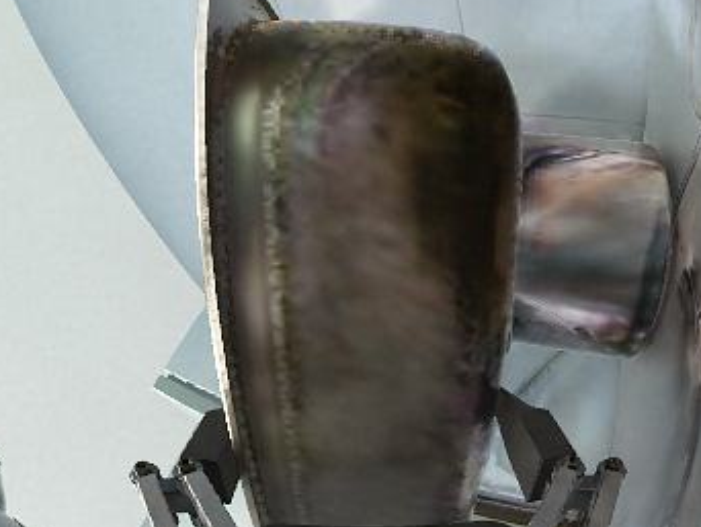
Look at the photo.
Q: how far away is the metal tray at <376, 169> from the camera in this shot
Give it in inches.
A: 4.2 in
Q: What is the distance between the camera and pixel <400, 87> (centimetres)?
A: 10.5 cm
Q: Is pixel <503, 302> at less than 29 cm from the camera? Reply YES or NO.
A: YES
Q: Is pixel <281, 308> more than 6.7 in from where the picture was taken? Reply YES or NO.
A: NO
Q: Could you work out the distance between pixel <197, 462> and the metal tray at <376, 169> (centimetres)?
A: 9.8 cm
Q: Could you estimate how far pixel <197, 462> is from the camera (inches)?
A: 4.0 in
